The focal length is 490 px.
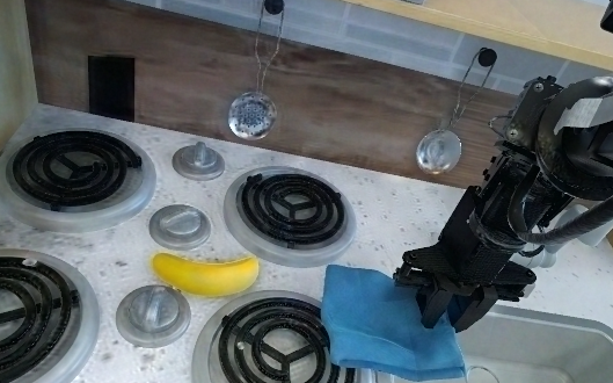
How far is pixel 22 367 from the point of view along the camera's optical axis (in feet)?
1.00

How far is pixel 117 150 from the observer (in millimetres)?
476

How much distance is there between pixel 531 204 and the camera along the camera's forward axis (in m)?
0.29

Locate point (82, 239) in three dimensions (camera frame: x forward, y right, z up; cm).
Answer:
(41.2, -18.7, -4.0)

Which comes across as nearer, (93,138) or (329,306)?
(329,306)

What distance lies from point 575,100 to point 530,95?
0.060 ft

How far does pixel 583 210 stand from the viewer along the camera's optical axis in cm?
44.1

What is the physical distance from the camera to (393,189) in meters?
0.57

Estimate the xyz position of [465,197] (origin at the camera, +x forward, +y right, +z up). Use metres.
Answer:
(0.342, 0.111, -0.005)

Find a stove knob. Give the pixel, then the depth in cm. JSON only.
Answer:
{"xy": [181, 218], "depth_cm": 43.2}

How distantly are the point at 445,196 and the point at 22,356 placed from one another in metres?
0.45

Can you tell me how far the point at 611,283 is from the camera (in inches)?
21.07

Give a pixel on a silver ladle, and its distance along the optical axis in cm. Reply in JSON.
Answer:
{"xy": [436, 158], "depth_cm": 55.7}

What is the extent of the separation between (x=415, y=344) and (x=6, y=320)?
0.950 ft

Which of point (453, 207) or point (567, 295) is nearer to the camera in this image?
point (567, 295)

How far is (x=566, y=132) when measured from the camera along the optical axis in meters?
0.20

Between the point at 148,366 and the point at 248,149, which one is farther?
the point at 248,149

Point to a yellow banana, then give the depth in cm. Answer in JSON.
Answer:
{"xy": [241, 277], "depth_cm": 39.2}

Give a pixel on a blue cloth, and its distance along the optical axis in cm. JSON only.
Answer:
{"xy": [367, 301], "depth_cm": 40.1}

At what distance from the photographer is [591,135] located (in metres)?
0.17

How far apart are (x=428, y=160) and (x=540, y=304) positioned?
0.19 metres
